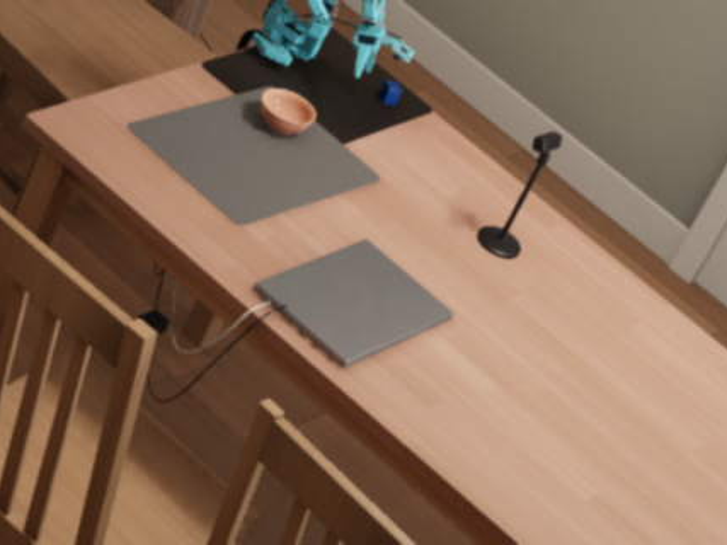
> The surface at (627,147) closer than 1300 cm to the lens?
yes
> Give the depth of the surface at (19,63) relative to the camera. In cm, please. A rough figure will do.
about 510 cm
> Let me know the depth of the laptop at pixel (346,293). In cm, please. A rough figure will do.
about 426 cm
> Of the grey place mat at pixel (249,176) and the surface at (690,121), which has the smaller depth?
the grey place mat at pixel (249,176)
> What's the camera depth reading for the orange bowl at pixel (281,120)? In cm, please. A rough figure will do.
about 455 cm
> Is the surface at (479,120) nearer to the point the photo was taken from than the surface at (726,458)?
no
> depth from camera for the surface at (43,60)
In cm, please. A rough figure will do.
about 509 cm
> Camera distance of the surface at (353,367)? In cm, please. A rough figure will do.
about 413 cm
